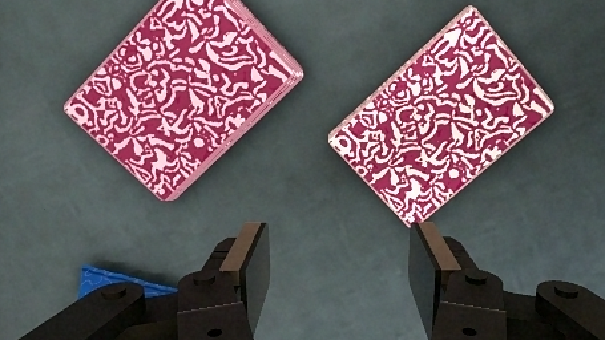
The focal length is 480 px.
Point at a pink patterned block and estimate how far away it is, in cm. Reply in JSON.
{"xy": [424, 129], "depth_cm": 23.0}
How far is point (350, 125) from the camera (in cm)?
22.9
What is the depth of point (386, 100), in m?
0.227
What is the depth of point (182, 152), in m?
0.227
